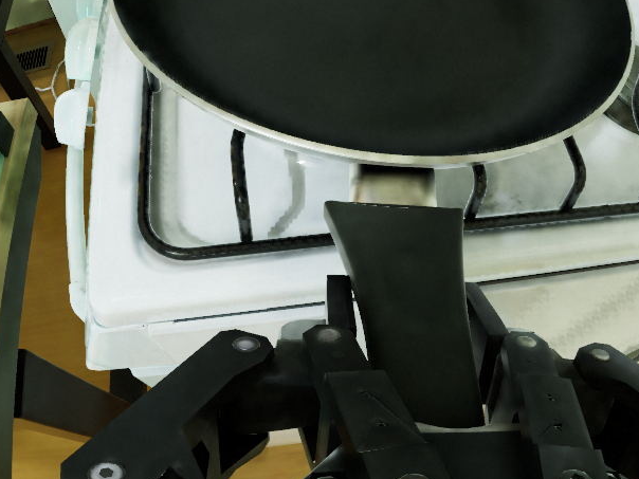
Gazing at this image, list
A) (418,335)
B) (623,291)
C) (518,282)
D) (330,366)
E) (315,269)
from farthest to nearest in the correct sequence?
(623,291) > (518,282) > (315,269) > (418,335) > (330,366)

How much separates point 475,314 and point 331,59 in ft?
0.531

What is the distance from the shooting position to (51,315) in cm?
119.7

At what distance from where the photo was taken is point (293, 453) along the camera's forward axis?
3.537ft

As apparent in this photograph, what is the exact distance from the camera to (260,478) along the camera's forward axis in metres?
1.054

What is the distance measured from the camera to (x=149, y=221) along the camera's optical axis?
27.1cm

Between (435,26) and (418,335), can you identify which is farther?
(435,26)

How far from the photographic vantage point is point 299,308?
28.5 cm

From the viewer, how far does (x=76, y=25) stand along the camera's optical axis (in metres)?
0.384

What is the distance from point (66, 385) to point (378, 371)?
2.250 feet

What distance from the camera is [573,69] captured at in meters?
0.253

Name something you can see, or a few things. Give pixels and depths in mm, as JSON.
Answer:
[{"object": "stove grate", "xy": [473, 224], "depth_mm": 272}]

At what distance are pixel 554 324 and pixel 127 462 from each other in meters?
0.384

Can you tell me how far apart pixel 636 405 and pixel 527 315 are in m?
0.259

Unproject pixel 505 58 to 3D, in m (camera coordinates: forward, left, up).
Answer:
(0.267, -0.098, 0.096)

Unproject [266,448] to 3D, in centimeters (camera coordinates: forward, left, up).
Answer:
(108.1, 11.0, -43.6)

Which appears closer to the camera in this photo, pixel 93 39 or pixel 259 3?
pixel 259 3

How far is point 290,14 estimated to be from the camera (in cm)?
27.1
